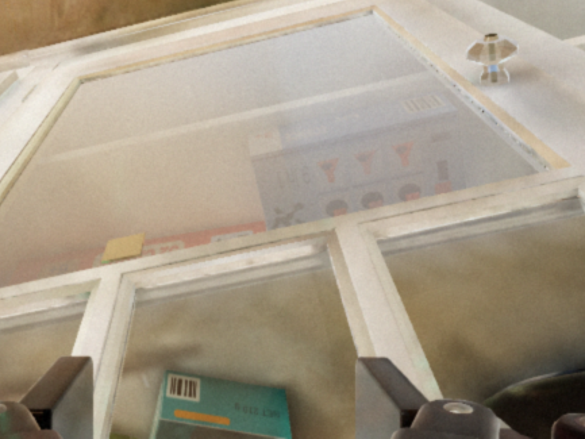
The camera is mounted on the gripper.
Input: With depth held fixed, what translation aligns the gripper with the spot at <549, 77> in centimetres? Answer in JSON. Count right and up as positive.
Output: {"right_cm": 24.0, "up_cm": 12.2}
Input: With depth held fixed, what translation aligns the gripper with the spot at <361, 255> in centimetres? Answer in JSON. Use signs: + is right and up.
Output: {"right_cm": 7.1, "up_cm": 0.9}
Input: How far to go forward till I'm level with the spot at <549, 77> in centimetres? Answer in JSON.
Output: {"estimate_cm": 35.5}
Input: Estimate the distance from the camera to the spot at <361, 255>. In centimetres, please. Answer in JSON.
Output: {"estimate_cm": 35.4}
